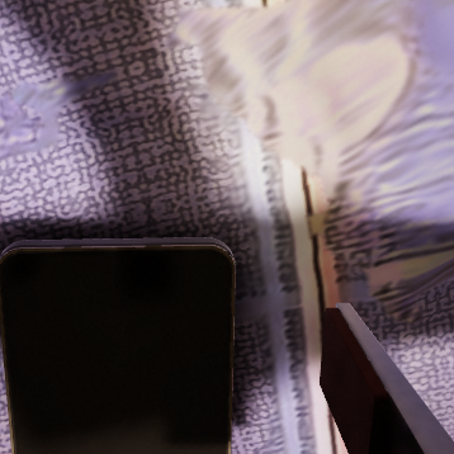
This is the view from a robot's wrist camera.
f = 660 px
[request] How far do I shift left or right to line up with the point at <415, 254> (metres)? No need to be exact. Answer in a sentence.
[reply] For the fingers to line up with the point at <415, 254>, the hand should shift 0.09 metres right.
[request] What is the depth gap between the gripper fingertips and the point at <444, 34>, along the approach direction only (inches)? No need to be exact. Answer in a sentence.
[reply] Measured along the approach axis, the fingertips are short of the point at <444, 34> by 2 inches.
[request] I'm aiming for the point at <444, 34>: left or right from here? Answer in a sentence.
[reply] To grasp the point at <444, 34>, the jaws have to slide right.
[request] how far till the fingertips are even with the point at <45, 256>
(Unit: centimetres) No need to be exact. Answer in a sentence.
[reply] The approach-axis offset between the TCP and the point at <45, 256> is 4 centimetres.
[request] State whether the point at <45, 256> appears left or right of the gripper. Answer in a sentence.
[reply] For alignment with the point at <45, 256>, the direction of travel is left.
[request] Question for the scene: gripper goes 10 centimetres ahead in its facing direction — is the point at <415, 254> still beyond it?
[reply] nope
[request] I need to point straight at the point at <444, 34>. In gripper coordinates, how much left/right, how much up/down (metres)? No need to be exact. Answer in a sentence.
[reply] In the gripper frame, pointing the fingers straight at the point at <444, 34> calls for a shift of 0.09 metres right and 0.08 metres up.
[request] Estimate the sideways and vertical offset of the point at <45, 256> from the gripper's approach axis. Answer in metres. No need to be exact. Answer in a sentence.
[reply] Aligning the claw with the point at <45, 256> in the gripper's frame takes 0.03 metres left and 0.01 metres up.
